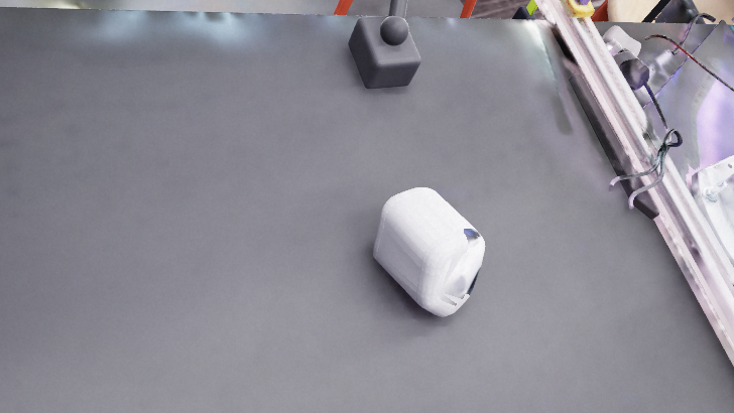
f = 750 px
### Let me check the distance from the white rounded cylinder seen at (436,249) to pixel (319,8). Use metres. Digits only.
1.41

### Quick check: how far is pixel (178,1) from pixel (471,279) (metres)? Digits only.
1.37

### In terms of depth, which comes first from the camera: pixel (163,2) or pixel (435,3)?
pixel (163,2)

### Depth estimate for the white rounded cylinder seen at (436,249), please. Use metres. Digits only.
0.56

### How far away from the viewer does pixel (665,9) sit (metres)? Digits only.
1.03

